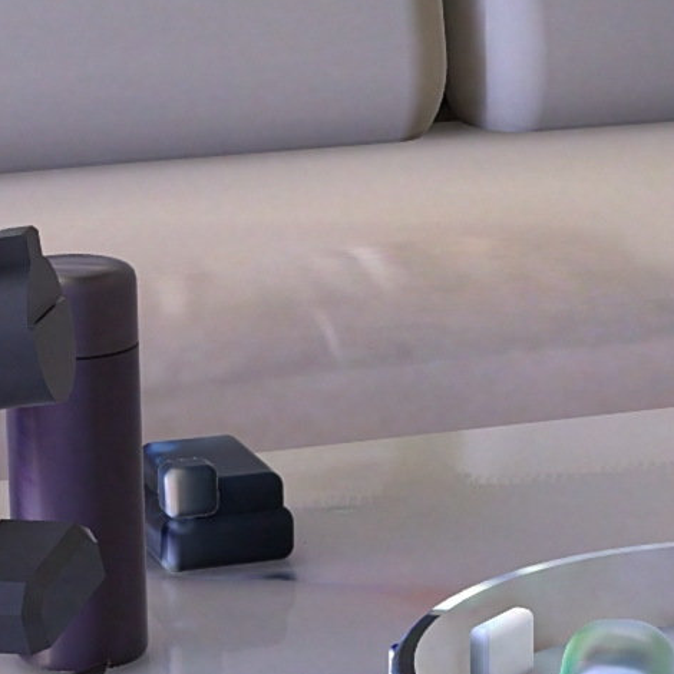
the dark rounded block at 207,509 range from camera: 1.57 m
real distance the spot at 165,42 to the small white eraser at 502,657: 1.74 m
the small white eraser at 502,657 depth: 1.23 m
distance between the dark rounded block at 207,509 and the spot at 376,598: 0.10 m
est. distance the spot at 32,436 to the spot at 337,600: 0.21 m
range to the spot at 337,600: 1.54 m
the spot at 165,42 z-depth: 2.91 m
